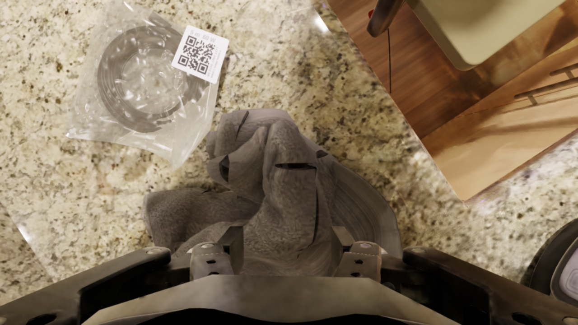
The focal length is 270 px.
Range to the clear plastic bag seen at x=159, y=65? The depth of the clear plastic bag seen at x=159, y=65 is 32 cm.
Is it pixel x=372, y=110 or pixel x=525, y=309 that's closer to the camera? When pixel x=372, y=110 and pixel x=525, y=309 are compared by distance to the camera, the closer is pixel x=525, y=309.
Which of the two, pixel x=546, y=99 or pixel x=93, y=149, is further from the camera? As for pixel x=546, y=99 and pixel x=93, y=149, the farther away is pixel x=546, y=99.
